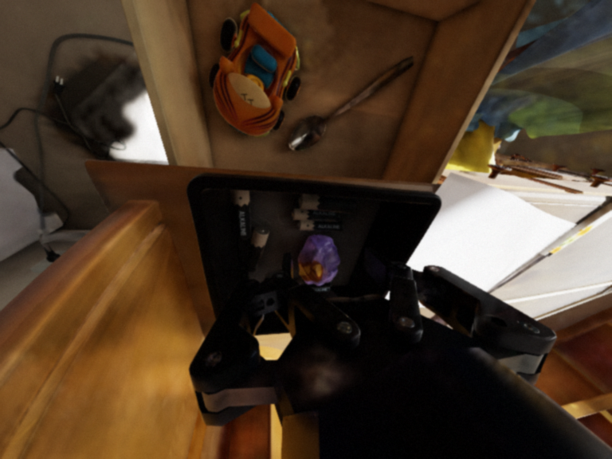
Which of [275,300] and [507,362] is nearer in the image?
[507,362]

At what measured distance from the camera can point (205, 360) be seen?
0.064 m

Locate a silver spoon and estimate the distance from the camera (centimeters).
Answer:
[307, 132], 28.6 centimeters

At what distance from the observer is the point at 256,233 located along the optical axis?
162 mm

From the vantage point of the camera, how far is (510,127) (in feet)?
1.693

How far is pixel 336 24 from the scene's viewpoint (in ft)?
0.735

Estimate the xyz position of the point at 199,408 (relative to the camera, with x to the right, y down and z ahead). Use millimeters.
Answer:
(-39, 66, 66)

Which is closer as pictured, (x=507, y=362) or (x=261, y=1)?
(x=507, y=362)

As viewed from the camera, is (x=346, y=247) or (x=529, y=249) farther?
(x=529, y=249)

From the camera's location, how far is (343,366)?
6.2cm

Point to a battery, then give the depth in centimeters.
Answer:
(240, 213), 14.7 centimeters

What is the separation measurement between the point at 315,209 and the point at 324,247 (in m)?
0.036

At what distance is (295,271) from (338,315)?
0.140 meters

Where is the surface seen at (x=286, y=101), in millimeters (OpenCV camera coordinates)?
(-28, -186, 260)

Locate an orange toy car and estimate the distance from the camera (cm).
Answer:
(260, 103), 20.7 cm

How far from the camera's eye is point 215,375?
2.38 inches

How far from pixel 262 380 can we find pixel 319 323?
29 mm

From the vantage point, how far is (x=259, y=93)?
7.79 inches

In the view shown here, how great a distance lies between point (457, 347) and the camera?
0.225 ft

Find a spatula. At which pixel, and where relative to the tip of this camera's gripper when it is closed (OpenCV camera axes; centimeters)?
(599,215), offset (38.5, -4.5, 7.5)

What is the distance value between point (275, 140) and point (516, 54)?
0.314 m
